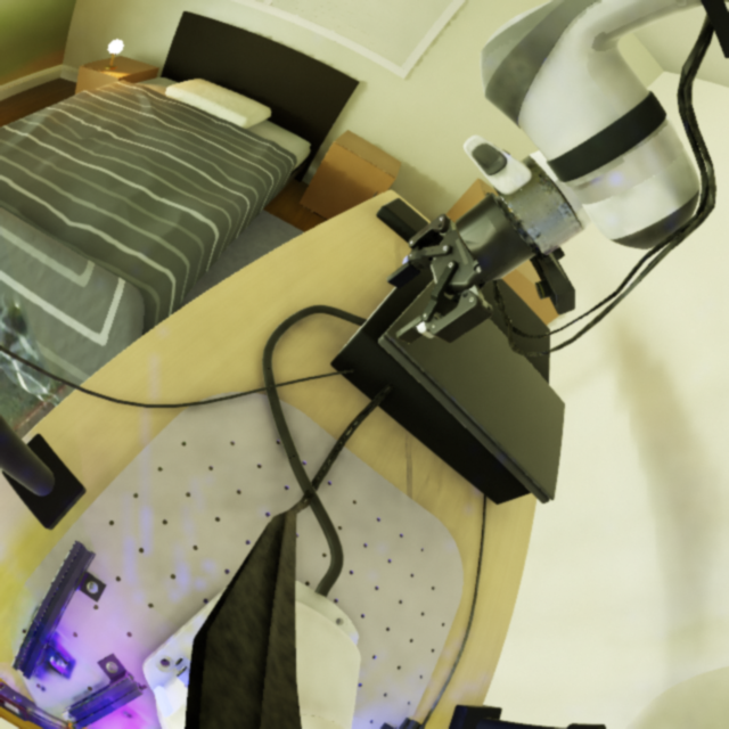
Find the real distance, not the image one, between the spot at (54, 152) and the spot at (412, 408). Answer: 1781 mm.
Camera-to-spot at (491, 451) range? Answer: 447 mm.
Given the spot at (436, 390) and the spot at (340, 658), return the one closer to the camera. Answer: The spot at (340, 658).
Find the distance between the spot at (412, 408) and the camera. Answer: 481 mm.
